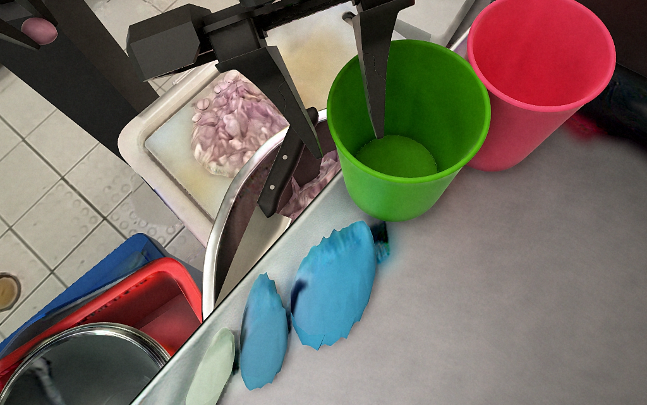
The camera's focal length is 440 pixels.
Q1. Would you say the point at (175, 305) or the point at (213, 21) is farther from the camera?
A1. the point at (175, 305)

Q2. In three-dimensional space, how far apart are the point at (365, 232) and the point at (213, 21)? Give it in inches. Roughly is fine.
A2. roughly 7 inches

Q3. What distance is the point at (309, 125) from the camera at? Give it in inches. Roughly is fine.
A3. roughly 10 inches

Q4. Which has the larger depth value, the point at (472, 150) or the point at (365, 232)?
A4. the point at (365, 232)

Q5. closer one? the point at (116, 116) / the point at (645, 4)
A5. the point at (645, 4)

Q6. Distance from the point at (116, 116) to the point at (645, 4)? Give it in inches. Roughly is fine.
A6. roughly 39 inches

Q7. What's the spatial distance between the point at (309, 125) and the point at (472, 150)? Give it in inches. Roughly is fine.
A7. roughly 4 inches

